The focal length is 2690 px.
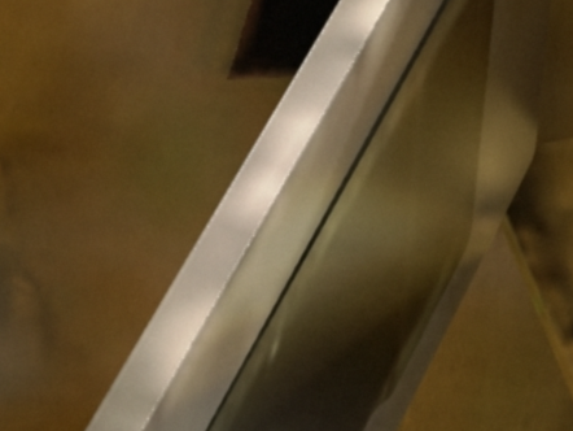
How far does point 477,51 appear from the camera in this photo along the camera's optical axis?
587 mm

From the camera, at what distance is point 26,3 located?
0.622 m

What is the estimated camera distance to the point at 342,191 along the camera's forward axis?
0.513 m

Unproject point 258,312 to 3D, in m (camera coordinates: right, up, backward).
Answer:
(-0.005, -0.017, -0.486)

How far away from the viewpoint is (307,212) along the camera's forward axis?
0.497 meters

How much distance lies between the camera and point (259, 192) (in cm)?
47.5

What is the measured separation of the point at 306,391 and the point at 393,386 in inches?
3.24

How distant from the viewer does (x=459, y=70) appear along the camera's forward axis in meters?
0.576

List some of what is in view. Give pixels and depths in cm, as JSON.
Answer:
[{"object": "microwave door", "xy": [414, 169], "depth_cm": 56.5}]

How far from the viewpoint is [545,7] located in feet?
2.126

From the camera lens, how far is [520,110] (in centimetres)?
65.9

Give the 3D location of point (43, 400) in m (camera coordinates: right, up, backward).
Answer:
(-0.066, -0.050, -0.733)
